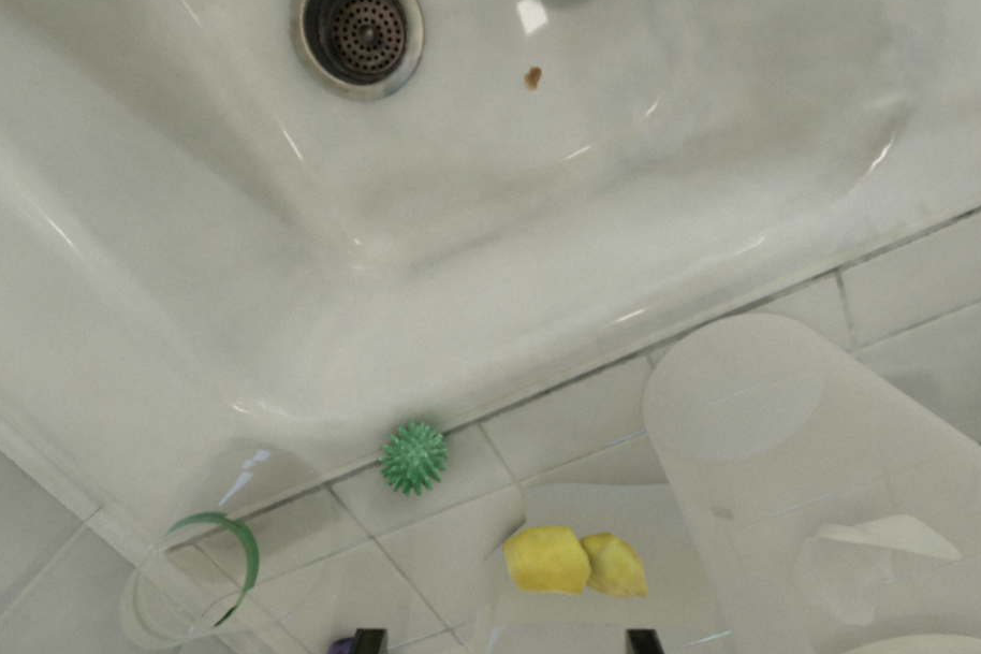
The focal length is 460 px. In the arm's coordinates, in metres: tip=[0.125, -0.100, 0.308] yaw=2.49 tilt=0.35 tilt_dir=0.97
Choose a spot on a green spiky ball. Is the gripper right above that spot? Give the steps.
Green spiky ball: pixel (405, 456)
Going straight down, the gripper lands at: (489, 239)
Gap right in the image: about -0.049 m
Gap up in the image: about -0.059 m
Image right, in the arm's axes = (cos(yaw), sin(yaw)) = (cos(2.49), sin(2.49)) = (-0.795, 0.606)
Image up, in the arm's axes = (-sin(yaw), cos(yaw)) = (-0.606, -0.795)
Move = gap right * image right + gap up * image up = -0.049 * (-0.795, 0.606) + (-0.059) * (-0.606, -0.795) = (0.075, 0.017) m
Goal = tip + move = (0.125, -0.100) + (0.075, 0.017) = (0.200, -0.083) m
Distance to move = sqrt(0.075^2 + 0.017^2) = 0.077 m
Lined up (within 0.02 m)? 0.077 >= 0.02, so no
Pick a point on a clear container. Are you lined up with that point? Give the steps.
Clear container: pixel (263, 512)
Going straight down, the gripper lands at: (489, 239)
Gap right in the image: about -0.150 m
Gap up in the image: about -0.126 m
Image right, in the arm's axes = (cos(yaw), sin(yaw)) = (cos(2.49), sin(2.49)) = (-0.795, 0.606)
Image up, in the arm's axes = (-sin(yaw), cos(yaw)) = (-0.606, -0.795)
Move = gap right * image right + gap up * image up = -0.150 * (-0.795, 0.606) + (-0.126) * (-0.606, -0.795) = (0.196, 0.009) m
Goal = tip + move = (0.125, -0.100) + (0.196, 0.009) = (0.321, -0.091) m
Distance to move = sqrt(0.196^2 + 0.009^2) = 0.196 m
Lined up (within 0.02 m)? 0.196 >= 0.02, so no
